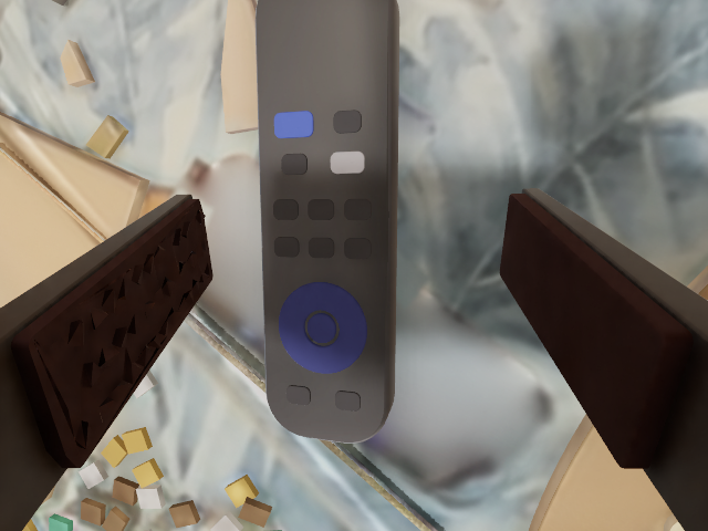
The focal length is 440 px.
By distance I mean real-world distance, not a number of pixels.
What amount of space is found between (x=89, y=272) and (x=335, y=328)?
0.079m

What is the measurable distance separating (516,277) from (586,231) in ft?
0.071

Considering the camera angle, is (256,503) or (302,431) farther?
(256,503)

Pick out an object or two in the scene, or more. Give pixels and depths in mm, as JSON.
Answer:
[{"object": "small beige tile chip", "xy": [71, 55], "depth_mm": 165}, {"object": "flat beige board", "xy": [110, 201], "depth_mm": 168}, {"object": "thin skewer", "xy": [358, 465], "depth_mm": 155}, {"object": "gold chip", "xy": [105, 138], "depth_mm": 168}, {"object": "loose chip", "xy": [91, 476], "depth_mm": 192}]

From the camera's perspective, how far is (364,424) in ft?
0.441

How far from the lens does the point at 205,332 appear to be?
0.533 feet

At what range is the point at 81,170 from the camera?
0.169 m

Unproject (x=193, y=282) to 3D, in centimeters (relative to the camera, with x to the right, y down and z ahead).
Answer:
(-3.3, 0.4, 9.1)

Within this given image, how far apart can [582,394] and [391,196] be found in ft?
0.249

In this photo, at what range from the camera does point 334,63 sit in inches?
4.82

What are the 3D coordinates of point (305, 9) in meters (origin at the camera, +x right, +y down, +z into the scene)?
(-0.013, -0.071, 0.123)

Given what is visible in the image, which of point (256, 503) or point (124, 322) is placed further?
point (256, 503)

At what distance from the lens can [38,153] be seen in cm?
17.4

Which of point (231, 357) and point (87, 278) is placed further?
point (231, 357)

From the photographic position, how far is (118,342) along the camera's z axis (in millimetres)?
63

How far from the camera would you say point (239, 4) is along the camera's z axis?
0.476 ft

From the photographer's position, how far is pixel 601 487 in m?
0.130

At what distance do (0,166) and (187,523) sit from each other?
0.538 feet
